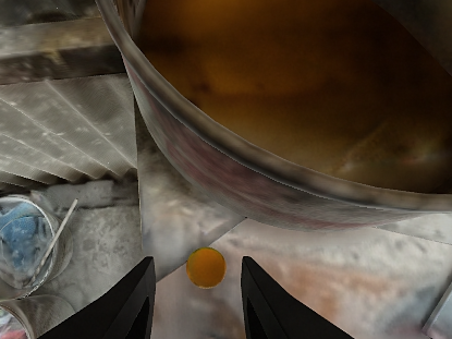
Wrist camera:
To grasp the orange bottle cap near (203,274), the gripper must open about 17 mm.
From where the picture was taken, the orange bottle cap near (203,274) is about 130 mm away.
